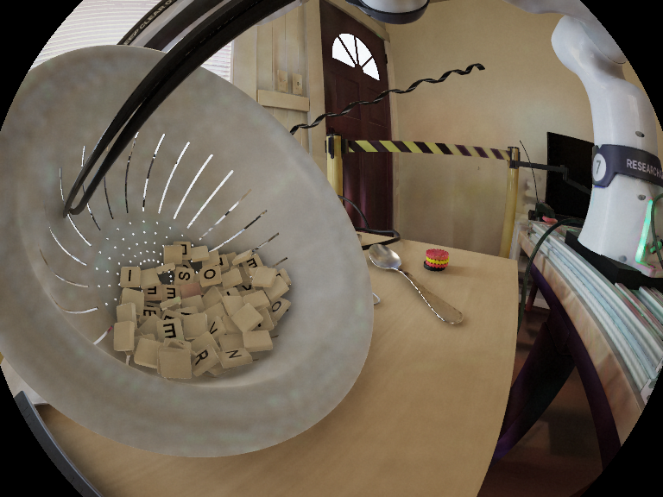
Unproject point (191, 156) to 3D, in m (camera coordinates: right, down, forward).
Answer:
(-0.142, -0.093, 0.205)

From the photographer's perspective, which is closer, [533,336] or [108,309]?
[108,309]

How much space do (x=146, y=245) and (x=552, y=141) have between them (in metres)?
1.764

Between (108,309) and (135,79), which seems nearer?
(135,79)

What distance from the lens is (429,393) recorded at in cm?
12.9

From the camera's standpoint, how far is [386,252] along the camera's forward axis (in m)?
0.352

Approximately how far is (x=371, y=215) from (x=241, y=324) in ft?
5.449

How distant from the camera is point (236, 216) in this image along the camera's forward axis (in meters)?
0.251

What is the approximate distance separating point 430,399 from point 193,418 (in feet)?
0.444

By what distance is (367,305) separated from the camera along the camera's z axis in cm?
16.1

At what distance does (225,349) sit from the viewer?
0.138 metres

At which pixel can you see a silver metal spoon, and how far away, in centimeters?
(382,255), 34.8 centimeters

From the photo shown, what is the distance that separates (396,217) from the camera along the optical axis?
205.0 centimetres

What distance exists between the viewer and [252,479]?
7.7 centimetres

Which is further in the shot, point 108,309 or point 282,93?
point 282,93

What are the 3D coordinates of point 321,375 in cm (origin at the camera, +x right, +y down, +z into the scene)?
(-0.4, 5.5, 9.5)

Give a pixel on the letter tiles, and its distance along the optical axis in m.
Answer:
(191, 305), 0.178 m

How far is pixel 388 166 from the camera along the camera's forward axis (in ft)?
6.100

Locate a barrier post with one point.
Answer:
(341, 146)

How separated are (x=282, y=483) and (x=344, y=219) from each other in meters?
0.204
